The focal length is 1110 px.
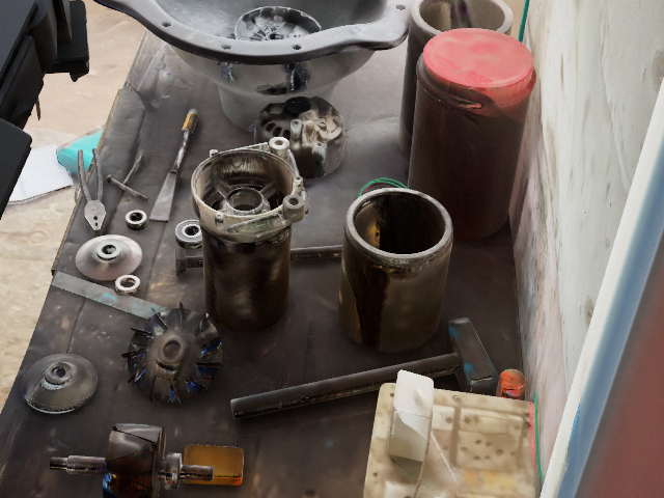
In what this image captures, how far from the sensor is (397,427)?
1.019 meters

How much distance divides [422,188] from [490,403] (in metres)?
0.329

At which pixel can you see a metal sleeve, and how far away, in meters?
(389, 260), 1.132 meters

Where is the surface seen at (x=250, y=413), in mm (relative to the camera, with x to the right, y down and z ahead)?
(-84, 170, 1139)

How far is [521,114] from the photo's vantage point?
1.258 metres

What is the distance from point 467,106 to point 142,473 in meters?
0.529

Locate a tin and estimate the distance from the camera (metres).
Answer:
(474, 191), 1.306 metres

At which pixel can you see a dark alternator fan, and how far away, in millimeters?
(192,335), 1178 millimeters

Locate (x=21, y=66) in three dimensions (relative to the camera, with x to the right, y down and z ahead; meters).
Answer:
(-0.264, -0.155, 0.939)

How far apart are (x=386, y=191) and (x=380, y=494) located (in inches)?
13.52

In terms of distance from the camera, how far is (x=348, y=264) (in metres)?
1.176

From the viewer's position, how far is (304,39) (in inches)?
53.18

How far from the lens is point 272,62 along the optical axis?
1327mm

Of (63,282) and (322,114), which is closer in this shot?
(63,282)

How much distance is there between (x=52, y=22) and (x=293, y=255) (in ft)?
1.398

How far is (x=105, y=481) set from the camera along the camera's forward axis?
3.308 ft

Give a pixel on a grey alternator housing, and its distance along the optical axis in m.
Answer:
[239,164], 1.207 m

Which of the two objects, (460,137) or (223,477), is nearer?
(223,477)

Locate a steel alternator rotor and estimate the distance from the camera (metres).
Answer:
(127,444), 1.016 metres

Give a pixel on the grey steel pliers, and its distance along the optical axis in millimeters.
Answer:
(95, 226), 1338 millimeters

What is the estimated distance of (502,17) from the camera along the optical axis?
1.381 metres

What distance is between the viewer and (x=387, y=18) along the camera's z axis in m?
1.400

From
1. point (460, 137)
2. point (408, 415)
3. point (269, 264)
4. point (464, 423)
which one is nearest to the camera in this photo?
point (408, 415)
